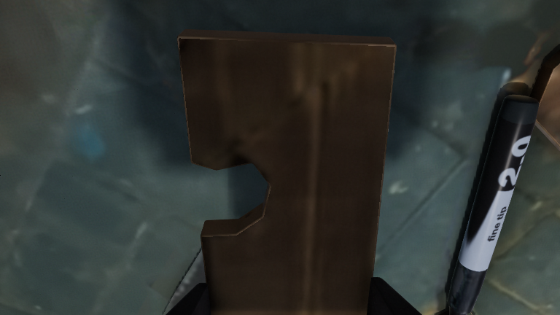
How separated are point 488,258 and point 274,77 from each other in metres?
0.135

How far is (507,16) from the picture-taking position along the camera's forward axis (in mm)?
138

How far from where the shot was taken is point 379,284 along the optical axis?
0.334 feet

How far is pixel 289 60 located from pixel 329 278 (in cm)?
6.0

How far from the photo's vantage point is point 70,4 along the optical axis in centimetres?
13.7

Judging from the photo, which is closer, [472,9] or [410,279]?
[472,9]

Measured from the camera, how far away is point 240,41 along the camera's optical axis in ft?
0.269

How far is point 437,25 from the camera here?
13.9cm

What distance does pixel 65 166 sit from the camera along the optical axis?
16.3 centimetres

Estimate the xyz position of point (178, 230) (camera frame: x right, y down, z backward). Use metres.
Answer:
(-0.046, 0.033, -0.176)

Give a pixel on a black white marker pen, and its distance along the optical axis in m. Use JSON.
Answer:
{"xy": [507, 151], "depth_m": 0.146}

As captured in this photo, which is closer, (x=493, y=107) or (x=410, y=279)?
(x=493, y=107)

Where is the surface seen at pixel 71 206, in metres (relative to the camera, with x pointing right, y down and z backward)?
(-0.091, 0.021, -0.171)

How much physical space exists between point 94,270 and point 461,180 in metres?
0.171

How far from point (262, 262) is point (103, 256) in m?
0.110

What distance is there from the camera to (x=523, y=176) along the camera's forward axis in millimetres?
164

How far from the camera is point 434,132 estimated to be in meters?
0.156

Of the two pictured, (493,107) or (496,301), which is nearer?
(493,107)
